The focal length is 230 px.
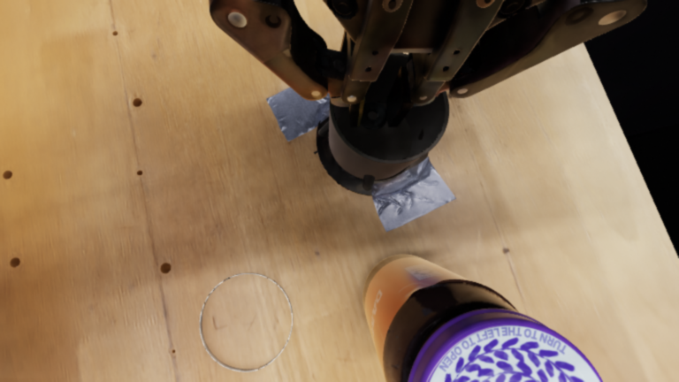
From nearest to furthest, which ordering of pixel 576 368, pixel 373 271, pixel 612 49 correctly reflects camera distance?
1. pixel 576 368
2. pixel 373 271
3. pixel 612 49

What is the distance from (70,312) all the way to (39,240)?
71mm

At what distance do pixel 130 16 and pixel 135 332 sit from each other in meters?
0.300

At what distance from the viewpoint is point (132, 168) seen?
21.4cm

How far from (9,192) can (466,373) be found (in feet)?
1.221

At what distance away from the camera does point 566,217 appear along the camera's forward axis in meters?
0.212

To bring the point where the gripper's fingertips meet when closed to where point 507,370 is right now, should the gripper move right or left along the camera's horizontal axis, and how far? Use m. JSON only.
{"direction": "right", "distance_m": 0.032}

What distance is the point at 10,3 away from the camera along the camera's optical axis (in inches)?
9.17

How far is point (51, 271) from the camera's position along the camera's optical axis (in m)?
0.202

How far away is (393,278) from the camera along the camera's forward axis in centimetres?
14.5

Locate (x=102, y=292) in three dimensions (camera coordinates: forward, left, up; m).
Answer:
(0.200, 0.206, -0.088)

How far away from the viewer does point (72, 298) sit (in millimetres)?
199

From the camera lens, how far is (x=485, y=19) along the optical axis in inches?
2.68

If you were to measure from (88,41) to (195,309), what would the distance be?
0.282 m

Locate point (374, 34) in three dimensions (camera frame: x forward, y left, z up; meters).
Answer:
(0.072, -0.011, 0.048)

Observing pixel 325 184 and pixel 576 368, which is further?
pixel 325 184

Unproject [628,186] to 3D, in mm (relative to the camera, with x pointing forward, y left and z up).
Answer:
(216, -270, 5)

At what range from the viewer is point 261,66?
22.7 centimetres

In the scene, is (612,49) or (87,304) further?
(612,49)

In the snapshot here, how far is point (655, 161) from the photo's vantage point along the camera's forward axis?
40.5 centimetres

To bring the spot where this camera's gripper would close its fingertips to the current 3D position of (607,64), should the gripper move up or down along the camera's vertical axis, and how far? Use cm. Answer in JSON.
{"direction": "up", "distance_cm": 15.6}

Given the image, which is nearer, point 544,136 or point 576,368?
point 576,368

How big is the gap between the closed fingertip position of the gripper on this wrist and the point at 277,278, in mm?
158

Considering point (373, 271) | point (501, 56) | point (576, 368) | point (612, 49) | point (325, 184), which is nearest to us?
point (576, 368)

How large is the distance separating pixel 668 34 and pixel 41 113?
75.5 cm

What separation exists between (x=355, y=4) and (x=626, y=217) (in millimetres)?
305

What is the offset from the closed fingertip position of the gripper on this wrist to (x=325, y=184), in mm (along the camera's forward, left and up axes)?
(49, 36, -48)
